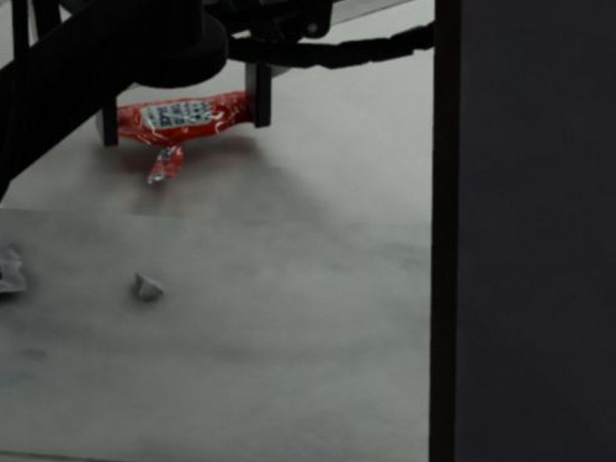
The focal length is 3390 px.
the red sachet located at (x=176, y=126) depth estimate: 1.54m
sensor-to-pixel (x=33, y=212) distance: 1.51m
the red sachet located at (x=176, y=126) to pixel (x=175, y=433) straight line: 0.21m
